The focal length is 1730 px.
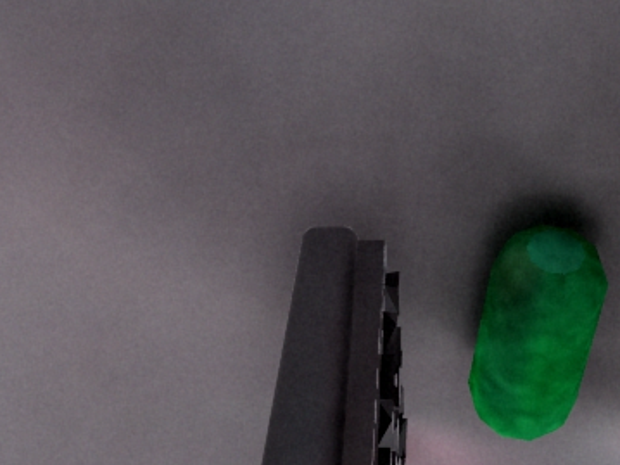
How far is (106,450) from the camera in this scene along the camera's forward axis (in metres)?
0.166

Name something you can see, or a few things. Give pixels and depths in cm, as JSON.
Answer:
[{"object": "small green pellet", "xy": [537, 320], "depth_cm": 13.5}]

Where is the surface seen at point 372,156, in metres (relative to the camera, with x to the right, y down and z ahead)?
(0.005, -0.006, 0.135)

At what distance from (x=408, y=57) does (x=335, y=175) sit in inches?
0.54

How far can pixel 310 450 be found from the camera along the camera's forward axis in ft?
0.375

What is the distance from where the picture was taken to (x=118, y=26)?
5.01 inches

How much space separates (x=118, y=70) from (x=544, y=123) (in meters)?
0.032

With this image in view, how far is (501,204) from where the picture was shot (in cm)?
13.8

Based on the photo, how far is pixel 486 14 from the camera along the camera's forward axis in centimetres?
12.4

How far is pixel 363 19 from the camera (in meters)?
0.125

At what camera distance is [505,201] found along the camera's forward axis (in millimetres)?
138

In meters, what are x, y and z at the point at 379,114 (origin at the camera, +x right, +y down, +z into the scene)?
(0.005, -0.009, 0.132)

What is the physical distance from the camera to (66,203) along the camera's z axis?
142mm
